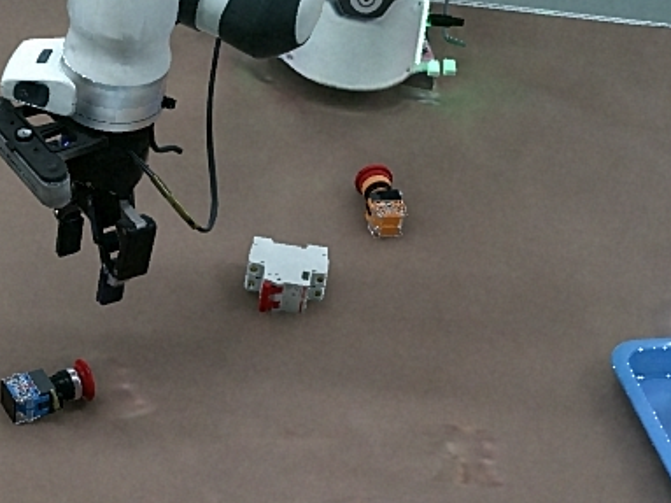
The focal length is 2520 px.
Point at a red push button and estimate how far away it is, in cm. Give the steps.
Location: (18, 389)
Edges: (2, 404), (92, 373)
Size in the image = sqrt((92 - 2)**2 + (404 - 373)**2) = 95 px
Real size ~ 8.5 cm
Depth = focal length * real size / size in the image = 2520 * 8.5 / 95 = 225.5 cm
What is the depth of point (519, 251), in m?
2.55
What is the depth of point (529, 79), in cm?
279.5
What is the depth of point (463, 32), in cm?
285.2
